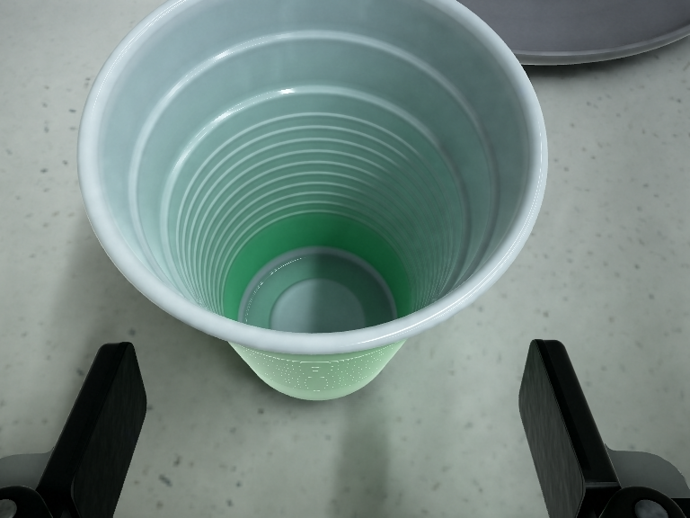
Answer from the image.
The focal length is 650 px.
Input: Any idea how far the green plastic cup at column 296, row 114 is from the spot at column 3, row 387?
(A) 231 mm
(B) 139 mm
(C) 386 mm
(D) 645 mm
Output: B
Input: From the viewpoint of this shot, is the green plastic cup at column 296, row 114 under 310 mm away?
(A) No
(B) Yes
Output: B
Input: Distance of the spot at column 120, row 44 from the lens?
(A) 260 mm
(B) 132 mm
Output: B
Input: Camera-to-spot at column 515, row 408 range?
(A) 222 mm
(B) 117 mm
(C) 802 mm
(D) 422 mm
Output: A
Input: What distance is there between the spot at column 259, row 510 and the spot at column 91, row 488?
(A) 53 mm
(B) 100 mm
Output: B
